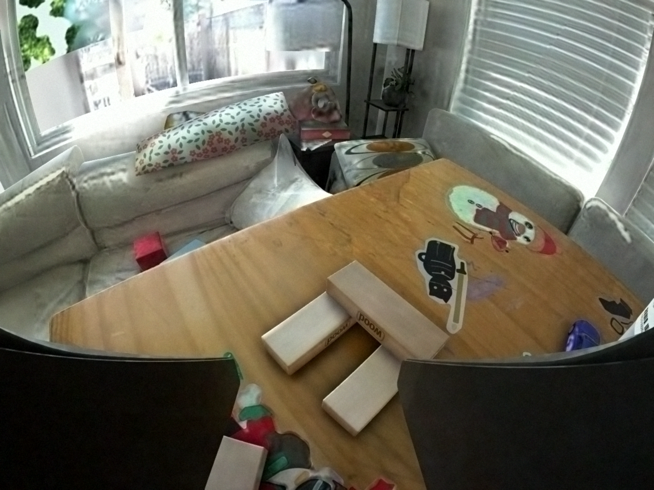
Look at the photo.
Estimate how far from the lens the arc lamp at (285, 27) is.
94.7 cm

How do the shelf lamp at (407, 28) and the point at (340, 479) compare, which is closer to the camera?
The point at (340, 479)

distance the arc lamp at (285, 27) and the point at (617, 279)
130.8 cm

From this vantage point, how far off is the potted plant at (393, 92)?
153.3 cm

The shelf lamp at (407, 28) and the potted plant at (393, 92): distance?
41.5 cm

